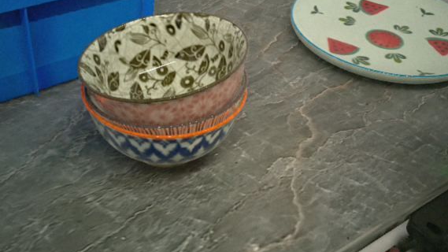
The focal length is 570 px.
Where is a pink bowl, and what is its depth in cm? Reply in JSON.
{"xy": [210, 51], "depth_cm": 43.3}
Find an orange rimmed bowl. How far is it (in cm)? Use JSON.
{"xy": [198, 142], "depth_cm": 37.8}
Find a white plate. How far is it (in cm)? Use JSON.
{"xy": [405, 47], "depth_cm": 59.1}
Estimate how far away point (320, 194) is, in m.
0.420
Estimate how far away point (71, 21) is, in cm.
46.4
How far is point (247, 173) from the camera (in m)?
0.430
